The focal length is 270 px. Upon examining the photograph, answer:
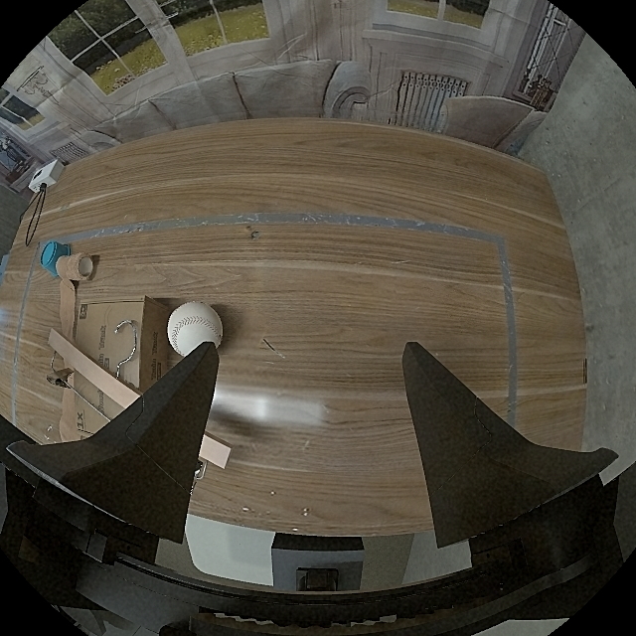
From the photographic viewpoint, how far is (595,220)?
31.0 cm

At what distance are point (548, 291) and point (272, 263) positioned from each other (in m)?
0.490

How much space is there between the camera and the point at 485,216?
1.304 ft

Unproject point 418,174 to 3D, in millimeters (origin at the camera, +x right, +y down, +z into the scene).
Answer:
(180, -257, 413)

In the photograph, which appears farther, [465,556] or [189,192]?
[465,556]

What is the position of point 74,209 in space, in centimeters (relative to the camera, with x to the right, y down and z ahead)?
(-58.1, -25.9, 41.9)

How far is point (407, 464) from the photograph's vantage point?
0.322 meters

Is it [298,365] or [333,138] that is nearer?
[298,365]

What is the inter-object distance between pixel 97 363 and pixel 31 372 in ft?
1.135

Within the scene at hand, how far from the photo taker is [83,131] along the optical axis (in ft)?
1.188

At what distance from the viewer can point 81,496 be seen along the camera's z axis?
30 millimetres

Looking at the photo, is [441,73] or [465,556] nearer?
[441,73]

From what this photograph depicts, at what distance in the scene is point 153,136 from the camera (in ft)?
1.480

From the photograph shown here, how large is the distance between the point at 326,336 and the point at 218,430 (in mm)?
200

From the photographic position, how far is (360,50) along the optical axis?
0.299 metres

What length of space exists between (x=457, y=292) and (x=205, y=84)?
0.589m

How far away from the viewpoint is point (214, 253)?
38.4 cm
